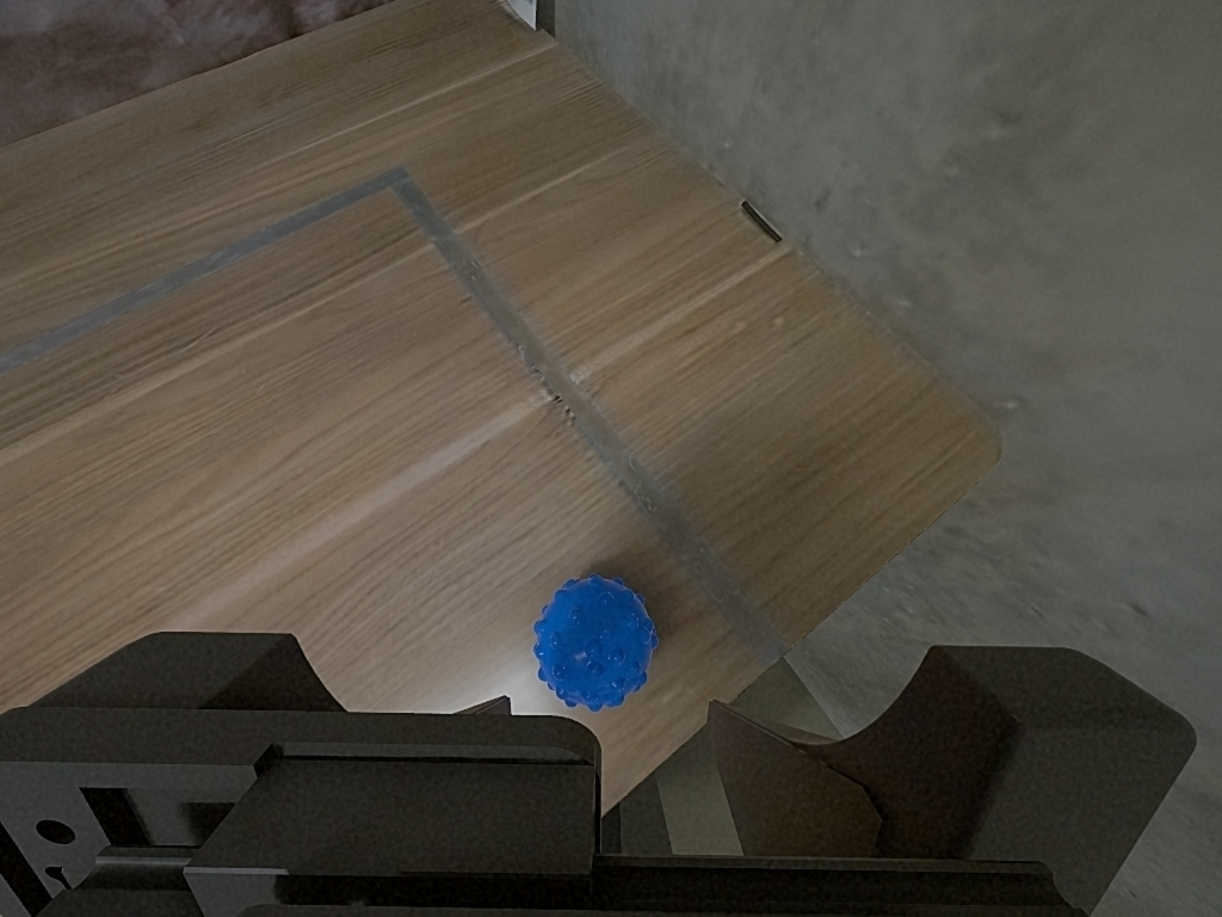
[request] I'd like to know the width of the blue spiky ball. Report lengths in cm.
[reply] about 6.1 cm
